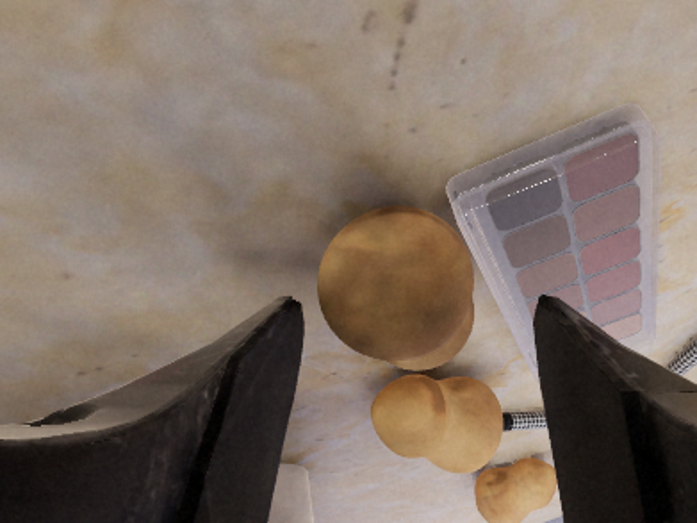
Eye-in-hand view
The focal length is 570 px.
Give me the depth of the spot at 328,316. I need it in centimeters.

14.1 cm or so.

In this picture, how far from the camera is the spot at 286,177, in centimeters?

It's about 13.9 cm away.

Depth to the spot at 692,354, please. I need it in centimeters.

It's 25.9 cm away.

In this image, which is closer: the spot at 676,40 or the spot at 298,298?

The spot at 676,40 sits closer.

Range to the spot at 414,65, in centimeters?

That's 11.9 cm.

